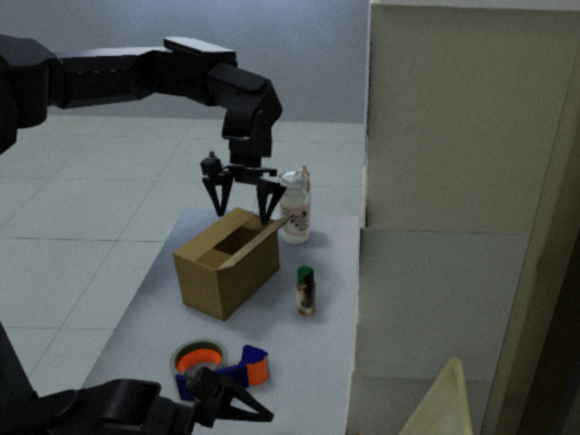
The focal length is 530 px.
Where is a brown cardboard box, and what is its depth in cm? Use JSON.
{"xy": [236, 266], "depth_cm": 102.1}
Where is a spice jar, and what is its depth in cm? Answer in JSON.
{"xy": [304, 300], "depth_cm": 103.0}
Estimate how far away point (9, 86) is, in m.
0.775
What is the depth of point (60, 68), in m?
0.861
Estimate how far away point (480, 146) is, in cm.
49.6
